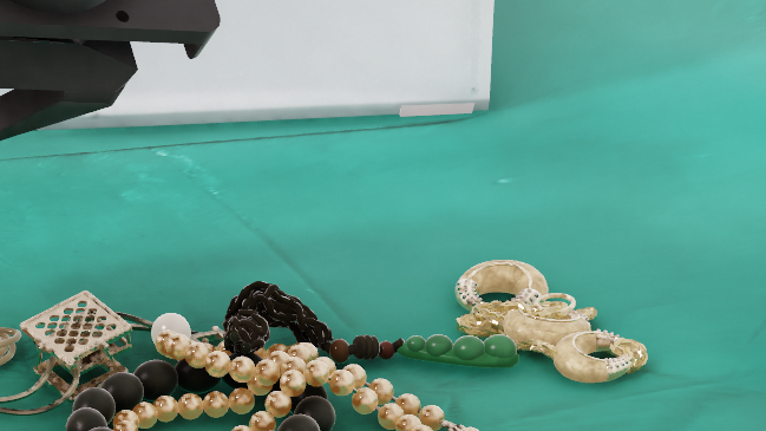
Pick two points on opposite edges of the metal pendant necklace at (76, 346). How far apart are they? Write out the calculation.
Physical size ≈ 2.9 cm
Opposite edges: (33, 368), (126, 322)
Apparent size = √((126 - 33)² + (368 - 322)²) = 104 px
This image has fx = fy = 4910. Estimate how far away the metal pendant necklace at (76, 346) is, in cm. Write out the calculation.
Distance from the camera = focal length × physical size / apparent size = 4910 × 2.9 / 104 = 136.9 cm
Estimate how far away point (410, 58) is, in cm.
156.4
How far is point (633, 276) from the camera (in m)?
1.451
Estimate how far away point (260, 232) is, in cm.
149.0
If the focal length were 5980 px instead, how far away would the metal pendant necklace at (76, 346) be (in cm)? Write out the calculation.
Distance from the camera = focal length × physical size / apparent size = 5980 × 2.9 / 104 = 166.8 cm
